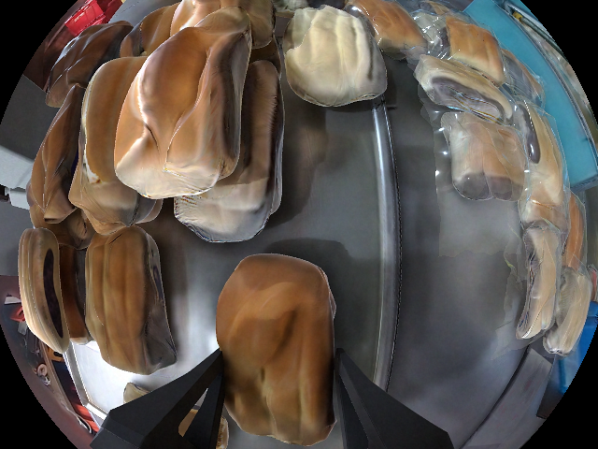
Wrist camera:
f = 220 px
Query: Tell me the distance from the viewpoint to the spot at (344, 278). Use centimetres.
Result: 13.6 centimetres.
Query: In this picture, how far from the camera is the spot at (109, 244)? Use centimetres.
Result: 10.9 centimetres.
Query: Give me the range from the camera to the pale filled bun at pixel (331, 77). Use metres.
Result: 0.115 metres.
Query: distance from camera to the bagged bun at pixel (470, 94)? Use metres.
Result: 0.111 metres.
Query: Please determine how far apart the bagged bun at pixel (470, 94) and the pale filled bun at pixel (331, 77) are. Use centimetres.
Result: 11.5 centimetres.
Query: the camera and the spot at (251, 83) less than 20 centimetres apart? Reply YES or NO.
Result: YES.
